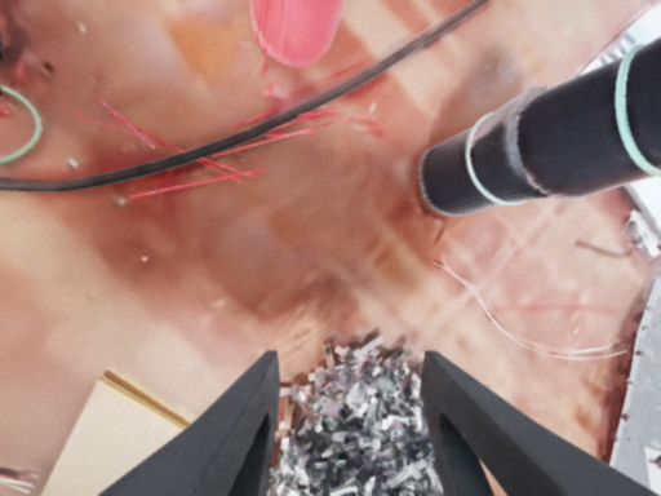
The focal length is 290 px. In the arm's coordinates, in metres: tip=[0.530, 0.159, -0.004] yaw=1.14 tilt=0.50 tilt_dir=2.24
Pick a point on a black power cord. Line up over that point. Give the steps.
Black power cord: at (429, 34)
Going straight down, the gripper lands at: (311, 322)
Offset right in the picture ≈ 0.064 m
Offset up in the picture ≈ 0.155 m
Picture right, in the arm's axes = (cos(yaw), sin(yaw)) = (cos(1.14), sin(1.14)) = (0.418, 0.909)
Picture up, in the arm's axes = (-sin(yaw), cos(yaw)) = (-0.909, 0.418)
Move = offset right × picture right + offset up × picture up = 0.064 × (0.418, 0.909) + 0.155 × (-0.909, 0.418) = (-0.114, 0.123) m
New position = tip + move = (0.530, 0.159) + (-0.114, 0.123) = (0.416, 0.282) m
Distance to move = √((-0.114)² + 0.123²) = 0.168 m
Lined up to begin with (within 0.02 m)? 0.168 ≥ 0.02, so no
